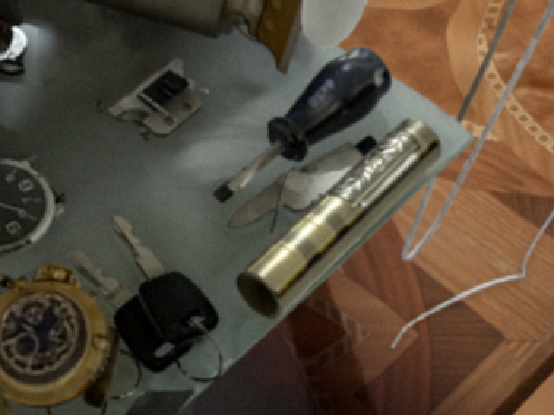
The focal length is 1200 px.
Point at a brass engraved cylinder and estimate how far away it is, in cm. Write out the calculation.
Position in the image: (383, 186)
Edges: (318, 194), (360, 237)
Size in pixels = sqrt((360 - 318)^2 + (237 - 194)^2) = 60 px
Physical size: about 2.4 cm
Depth = focal length * physical size / size in pixels = 1200 * 2.4 / 60 = 48.0 cm
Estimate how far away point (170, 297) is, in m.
0.458
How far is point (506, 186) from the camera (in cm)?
144.3
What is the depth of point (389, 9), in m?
1.585
